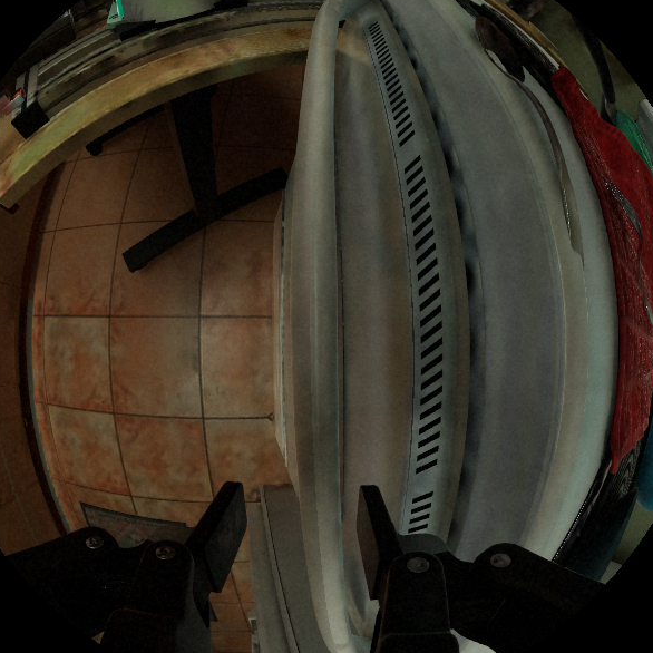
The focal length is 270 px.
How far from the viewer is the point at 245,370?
0.898 meters

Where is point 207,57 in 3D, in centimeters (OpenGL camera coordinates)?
(-13.9, 32.1, -18.6)

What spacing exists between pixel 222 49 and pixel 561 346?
42.0 centimetres

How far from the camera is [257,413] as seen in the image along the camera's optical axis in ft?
2.961

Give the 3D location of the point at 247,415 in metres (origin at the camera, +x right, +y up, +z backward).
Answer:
(-0.273, -0.313, -0.892)

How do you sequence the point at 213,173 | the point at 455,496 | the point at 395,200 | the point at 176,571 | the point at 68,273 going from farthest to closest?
1. the point at 68,273
2. the point at 213,173
3. the point at 395,200
4. the point at 455,496
5. the point at 176,571

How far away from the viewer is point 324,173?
107 millimetres

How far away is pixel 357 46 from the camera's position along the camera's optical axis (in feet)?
0.568

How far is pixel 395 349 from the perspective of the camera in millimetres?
160

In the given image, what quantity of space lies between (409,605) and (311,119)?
0.578 feet

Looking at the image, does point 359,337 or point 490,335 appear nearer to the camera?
point 490,335

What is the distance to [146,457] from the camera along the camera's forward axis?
0.770 metres

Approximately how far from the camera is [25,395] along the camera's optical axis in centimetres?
58.2

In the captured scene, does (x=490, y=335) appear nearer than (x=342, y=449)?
Yes

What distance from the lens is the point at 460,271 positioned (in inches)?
4.93

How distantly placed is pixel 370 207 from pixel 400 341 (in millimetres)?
102

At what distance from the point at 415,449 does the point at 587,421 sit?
0.310 ft
